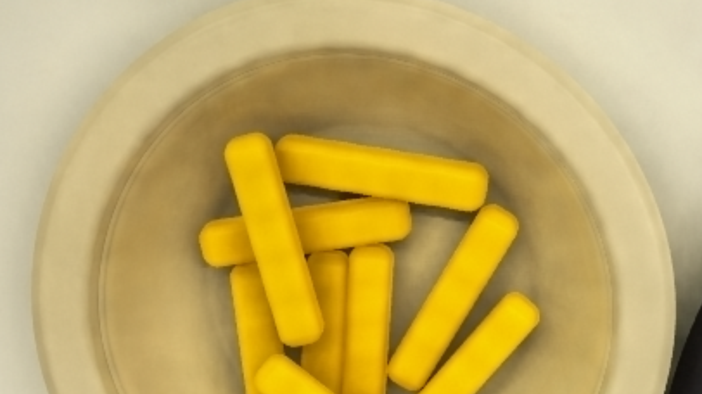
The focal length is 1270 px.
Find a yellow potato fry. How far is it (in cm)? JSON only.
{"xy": [274, 261], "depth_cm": 32.1}
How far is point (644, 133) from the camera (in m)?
0.335
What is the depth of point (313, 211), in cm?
33.0
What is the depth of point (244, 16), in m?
0.294
